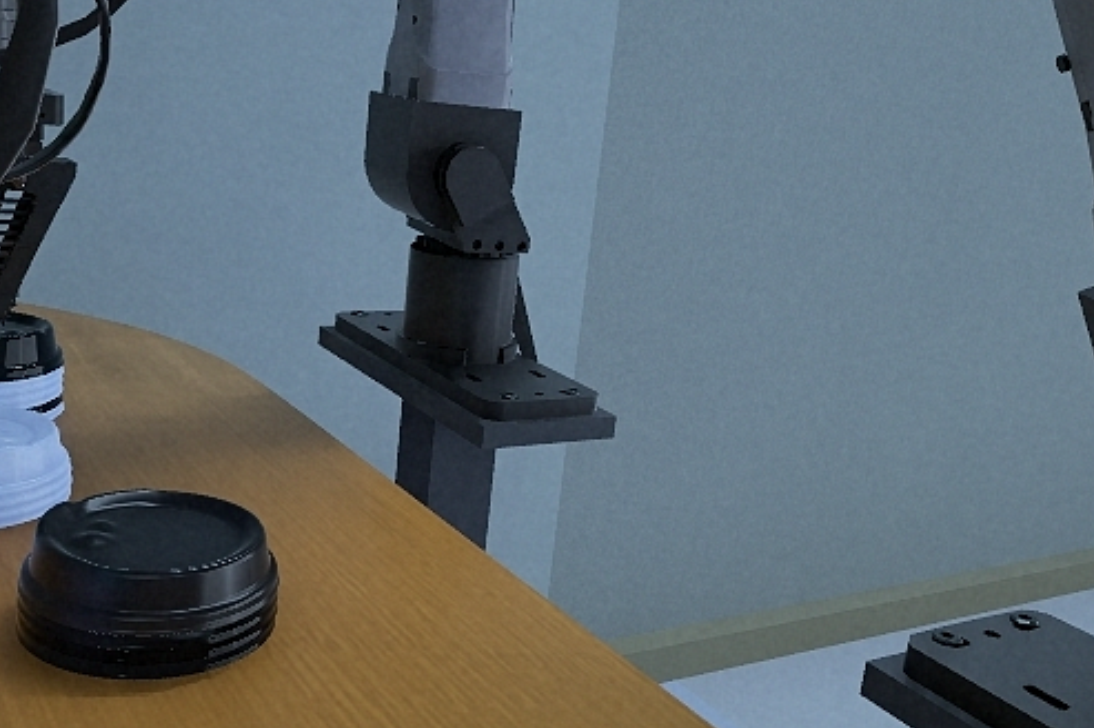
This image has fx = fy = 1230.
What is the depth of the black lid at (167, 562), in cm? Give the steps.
Actual size ≈ 7.9 cm
Edge pixels: (22, 562), (276, 562)
Size in pixels = 276 - 22 = 254 px
Distance from the camera = focal length × actual size / size in pixels = 1230 × 7.9 / 254 = 38.3 cm
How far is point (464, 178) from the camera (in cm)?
62.8
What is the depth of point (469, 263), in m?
0.661
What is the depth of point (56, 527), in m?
0.392
